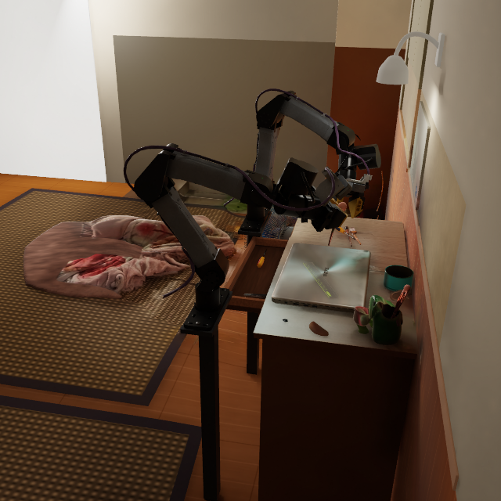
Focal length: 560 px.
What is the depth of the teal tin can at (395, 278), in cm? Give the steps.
True span ≈ 7.8 cm
Opposite edges: (383, 278), (412, 278)
Span in pixels = 412 - 383 = 29 px
Depth = focal length · true span / span in pixels = 560 · 7.8 / 29 = 150.6 cm
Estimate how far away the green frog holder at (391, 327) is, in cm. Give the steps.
True span ≈ 12.2 cm
Opposite edges: (357, 306), (400, 333)
Span in pixels = √((400 - 357)² + (333 - 306)²) = 51 px
Depth = focal length · true span / span in pixels = 560 · 12.2 / 51 = 134.0 cm
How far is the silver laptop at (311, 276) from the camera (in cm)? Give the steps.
True span ≈ 24.3 cm
Opposite edges: (281, 273), (367, 282)
Span in pixels = √((367 - 281)² + (282 - 273)²) = 86 px
Depth = focal length · true span / span in pixels = 560 · 24.3 / 86 = 158.2 cm
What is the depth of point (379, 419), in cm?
142.4
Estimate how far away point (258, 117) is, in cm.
179.3
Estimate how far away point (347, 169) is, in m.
1.723
